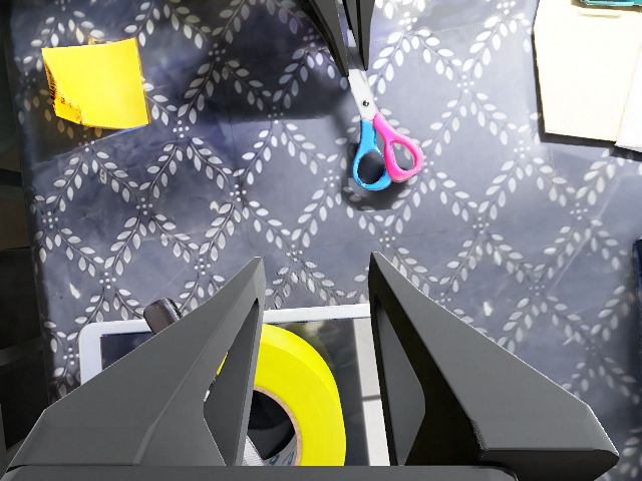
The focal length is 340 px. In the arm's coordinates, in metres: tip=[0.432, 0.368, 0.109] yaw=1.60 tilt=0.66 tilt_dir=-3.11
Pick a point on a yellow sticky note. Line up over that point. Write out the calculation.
Yellow sticky note: at (90, 73)
Going straight down, the gripper lands at: (320, 250)
Gap right in the picture ≈ -0.196 m
Gap up in the picture ≈ 0.153 m
Picture right, in the arm's axes = (cos(yaw), sin(yaw)) = (cos(1.60), sin(1.60)) = (-0.029, 1.000)
Picture up, in the arm's axes = (-sin(yaw), cos(yaw)) = (-1.000, -0.029)
Move = gap right · picture right + gap up · picture up = -0.196 · (-0.029, 1.000) + 0.153 · (-1.000, -0.029) = (-0.147, -0.200) m
Target = tip + move = (0.432, 0.368) + (-0.147, -0.200) = (0.285, 0.168) m
Length of the move = √((-0.147)² + (-0.200)²) = 0.248 m
Lined up before moving (within 0.02 m)? 0.248 ≥ 0.02, so no
